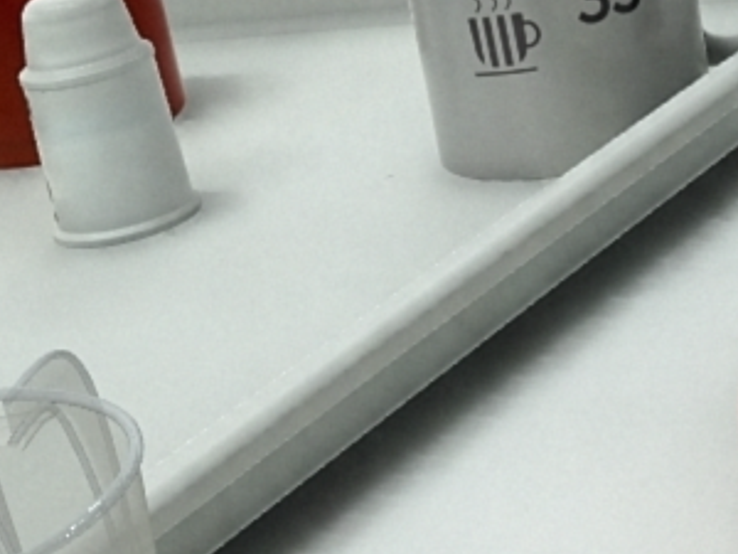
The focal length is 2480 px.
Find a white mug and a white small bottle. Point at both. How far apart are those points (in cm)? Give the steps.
White mug: pixel (567, 33), depth ≈ 67.3 cm
White small bottle: pixel (107, 124), depth ≈ 70.9 cm
Offset in the image plane ≈ 13.0 cm
Depth offset = 70.9 − 67.3 = 3.6 cm
Total distance = √(offset in the image plane² + depth offset²) = √(13.0² + 3.6²) = 13.5 cm
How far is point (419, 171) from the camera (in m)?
0.73
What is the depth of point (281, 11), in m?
0.94
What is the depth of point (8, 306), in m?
0.69
